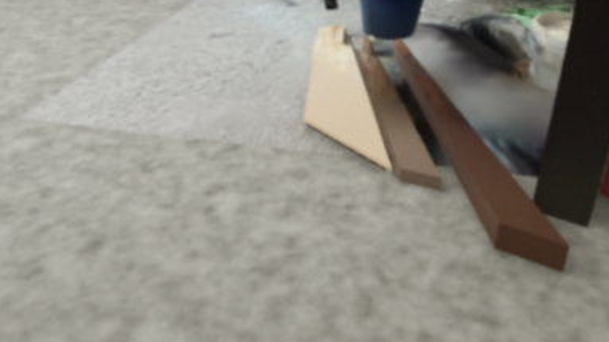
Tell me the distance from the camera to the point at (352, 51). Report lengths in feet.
I'd estimate 8.0 feet.
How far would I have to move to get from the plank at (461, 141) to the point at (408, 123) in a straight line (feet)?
~0.8 feet
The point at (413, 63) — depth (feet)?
Roughly 7.3 feet.
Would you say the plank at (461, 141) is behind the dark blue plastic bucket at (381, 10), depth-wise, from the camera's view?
No
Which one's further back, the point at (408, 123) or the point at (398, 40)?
I'd go with the point at (398, 40).
